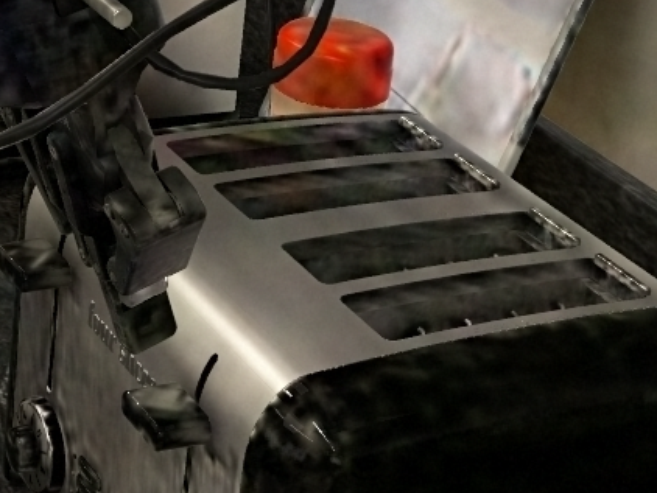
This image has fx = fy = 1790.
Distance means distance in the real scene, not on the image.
What is the direct line distance between the point at column 611, row 310 and the point at column 586, row 389? Answer in a sentence.
=> That's roughly 4.9 cm.
what depth is the point at column 335, row 81 at
Tell me briefly.
=> 106.5 cm or so.
Along the viewing direction, how far away is the point at column 304, row 467? Tell me briefly.
=> 67.5 cm from the camera.
Is distance camera to the point at column 200, row 246 smaller than 200 cm? Answer yes or no.
=> yes
Which is farther from the spot the photo was taken from, the point at column 611, row 310 or the point at column 645, row 126? Answer in a sentence.
=> The point at column 645, row 126 is further.
is the camera less than 91 cm away from the point at column 436, row 414
Answer yes or no.
=> yes
Please verify whether the lens is less than 45 cm from the point at column 586, row 389. Answer yes or no.
=> no
